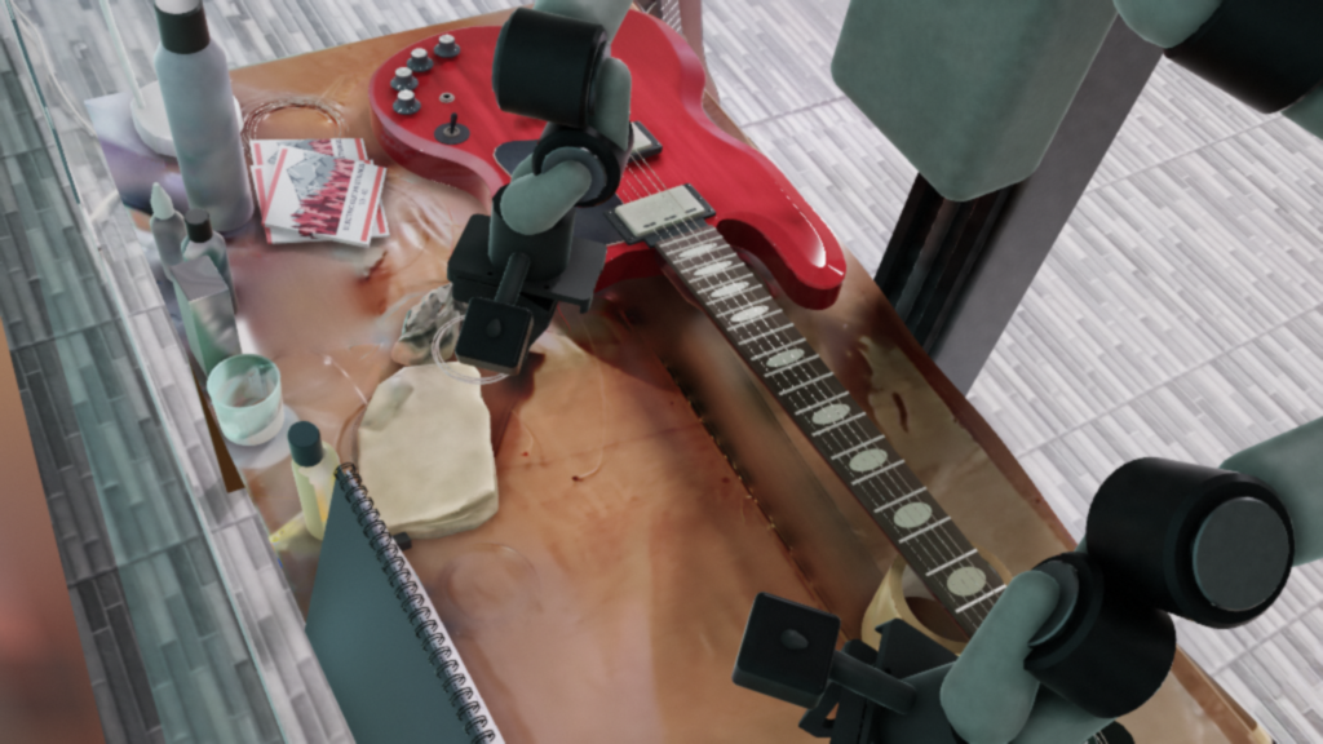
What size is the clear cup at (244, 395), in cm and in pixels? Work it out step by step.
Real span ~ 6.9 cm
Edges: (240, 354), (249, 445)
Span in the image = sqrt((249 - 240)**2 + (445 - 354)**2) = 91 px
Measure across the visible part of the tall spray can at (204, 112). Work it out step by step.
Real span ~ 5.1 cm
Edges: (167, 120), (234, 107)
Span in the image = sqrt((234 - 167)**2 + (120 - 107)**2) = 68 px
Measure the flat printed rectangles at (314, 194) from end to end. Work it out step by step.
Real span ~ 9.8 cm
Edges: (270, 185), (378, 209)
Span in the image = sqrt((378 - 270)**2 + (209 - 185)**2) = 111 px
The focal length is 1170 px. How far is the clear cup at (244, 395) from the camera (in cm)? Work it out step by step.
Depth = focal length * real span / span in the image = 1170 * 6.9 / 91 = 88.7 cm
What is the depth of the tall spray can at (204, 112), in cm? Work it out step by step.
Depth = focal length * real span / span in the image = 1170 * 5.1 / 68 = 87.8 cm
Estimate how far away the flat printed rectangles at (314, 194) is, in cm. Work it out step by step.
Depth = focal length * real span / span in the image = 1170 * 9.8 / 111 = 103.3 cm
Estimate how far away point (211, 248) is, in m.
0.89
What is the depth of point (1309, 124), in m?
0.58
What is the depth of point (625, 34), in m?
1.19
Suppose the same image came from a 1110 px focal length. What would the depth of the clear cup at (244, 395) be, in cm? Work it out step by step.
Depth = focal length * real span / span in the image = 1110 * 6.9 / 91 = 84.2 cm
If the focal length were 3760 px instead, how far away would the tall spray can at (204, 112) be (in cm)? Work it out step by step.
Depth = focal length * real span / span in the image = 3760 * 5.1 / 68 = 282.0 cm
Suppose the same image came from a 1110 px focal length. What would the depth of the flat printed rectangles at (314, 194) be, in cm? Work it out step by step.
Depth = focal length * real span / span in the image = 1110 * 9.8 / 111 = 98.0 cm
